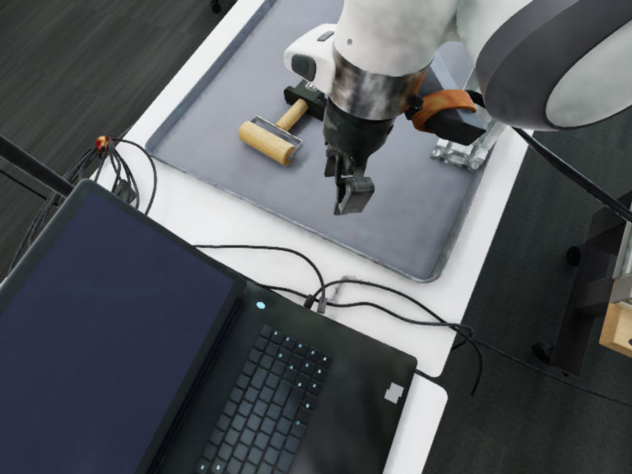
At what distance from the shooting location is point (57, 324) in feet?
0.870

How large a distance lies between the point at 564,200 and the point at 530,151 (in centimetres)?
23.9

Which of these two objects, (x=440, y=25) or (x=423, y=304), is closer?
(x=440, y=25)

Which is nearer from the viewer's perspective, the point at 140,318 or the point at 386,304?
the point at 140,318

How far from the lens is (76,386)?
288 millimetres

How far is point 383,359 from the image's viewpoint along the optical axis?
44.6 centimetres

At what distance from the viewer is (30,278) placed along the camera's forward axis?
0.797 ft

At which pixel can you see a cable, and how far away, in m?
(471, 334), 0.512 m

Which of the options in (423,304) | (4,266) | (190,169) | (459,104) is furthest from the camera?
(4,266)

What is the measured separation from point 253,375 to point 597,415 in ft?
3.807

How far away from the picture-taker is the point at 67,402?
28.3cm

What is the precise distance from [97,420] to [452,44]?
35.51 inches

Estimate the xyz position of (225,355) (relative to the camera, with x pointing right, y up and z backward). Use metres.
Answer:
(-0.135, -0.174, -0.442)

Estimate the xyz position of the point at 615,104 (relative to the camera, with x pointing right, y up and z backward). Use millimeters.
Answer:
(168, 75, -202)

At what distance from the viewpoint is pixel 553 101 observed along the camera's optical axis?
0.651ft

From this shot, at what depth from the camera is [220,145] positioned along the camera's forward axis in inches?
25.33

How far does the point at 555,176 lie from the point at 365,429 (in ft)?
4.515

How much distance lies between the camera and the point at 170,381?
382 millimetres
